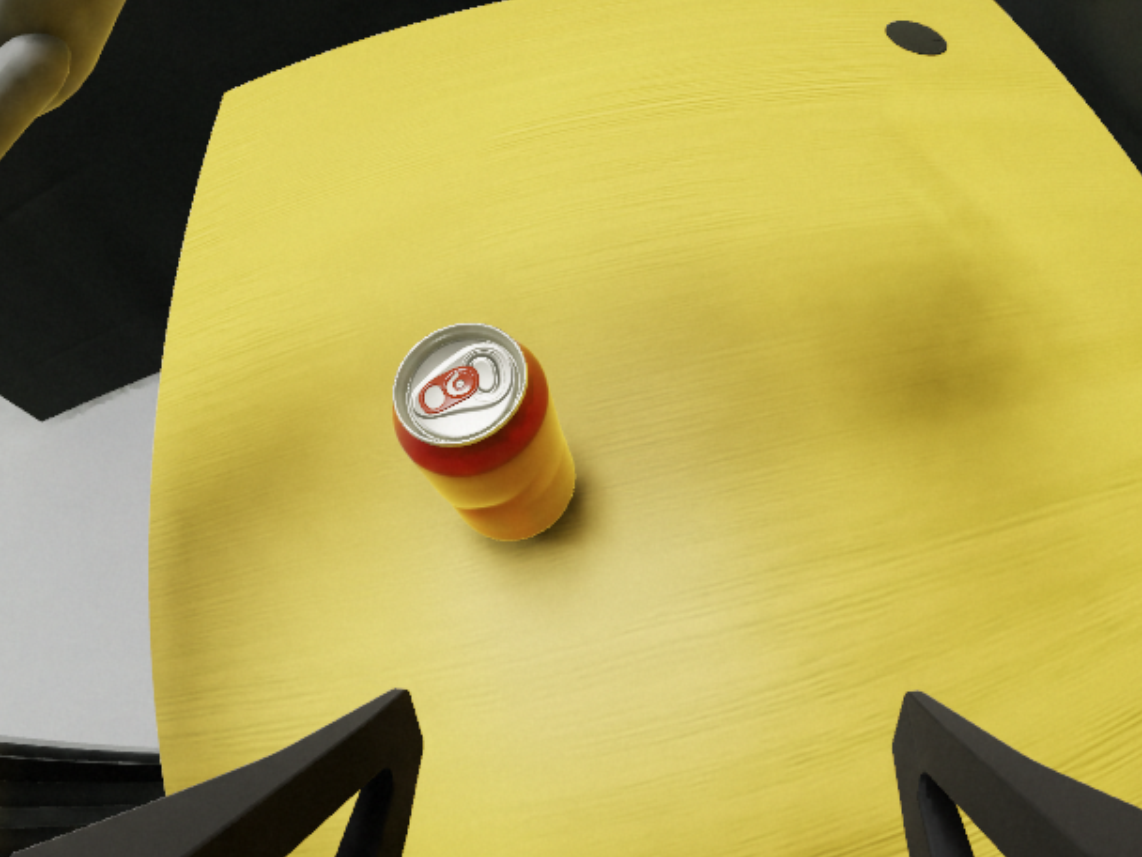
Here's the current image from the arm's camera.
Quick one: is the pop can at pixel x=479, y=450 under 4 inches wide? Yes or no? Yes.
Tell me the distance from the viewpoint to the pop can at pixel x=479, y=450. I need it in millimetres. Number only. 246
